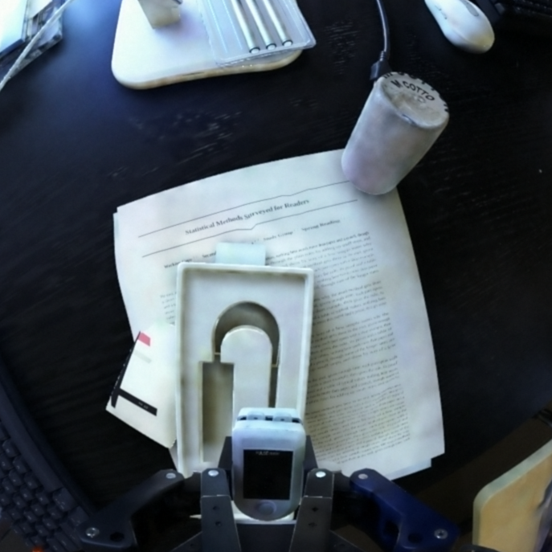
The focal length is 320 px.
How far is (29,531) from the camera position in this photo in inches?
7.14

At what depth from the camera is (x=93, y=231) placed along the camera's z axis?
229mm

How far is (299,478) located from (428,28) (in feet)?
1.345

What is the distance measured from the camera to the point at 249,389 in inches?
8.24

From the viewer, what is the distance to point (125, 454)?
0.747 feet

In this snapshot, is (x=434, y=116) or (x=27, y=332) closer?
(x=434, y=116)

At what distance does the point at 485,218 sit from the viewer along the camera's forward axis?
9.44 inches

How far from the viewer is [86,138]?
0.230m

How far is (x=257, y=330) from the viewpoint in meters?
0.211

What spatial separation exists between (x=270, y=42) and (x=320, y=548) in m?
0.310

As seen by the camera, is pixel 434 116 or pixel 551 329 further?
pixel 551 329

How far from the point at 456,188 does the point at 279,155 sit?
0.508 ft

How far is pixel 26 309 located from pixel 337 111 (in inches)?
12.72

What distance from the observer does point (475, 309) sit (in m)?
0.238

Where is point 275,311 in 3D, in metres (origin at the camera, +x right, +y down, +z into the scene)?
(-0.001, 0.023, 0.211)

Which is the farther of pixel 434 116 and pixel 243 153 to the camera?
pixel 243 153

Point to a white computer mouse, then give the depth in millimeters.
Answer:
(450,10), 215 millimeters

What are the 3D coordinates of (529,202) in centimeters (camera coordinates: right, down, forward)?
(25.1, -7.4, 24.2)
